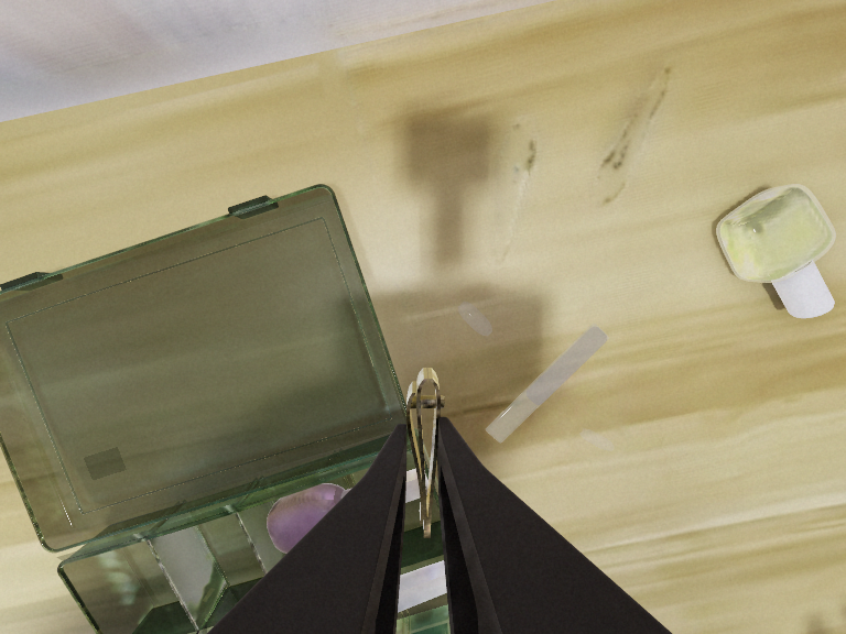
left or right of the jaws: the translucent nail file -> Right
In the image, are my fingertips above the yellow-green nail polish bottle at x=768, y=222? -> No
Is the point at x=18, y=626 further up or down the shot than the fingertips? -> Down
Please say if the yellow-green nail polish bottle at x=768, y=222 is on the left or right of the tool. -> Right
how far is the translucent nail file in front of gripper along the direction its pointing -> 2.7 inches
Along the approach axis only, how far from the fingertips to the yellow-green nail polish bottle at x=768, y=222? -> 2.6 inches
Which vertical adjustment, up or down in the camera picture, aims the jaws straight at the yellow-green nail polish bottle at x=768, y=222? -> Up
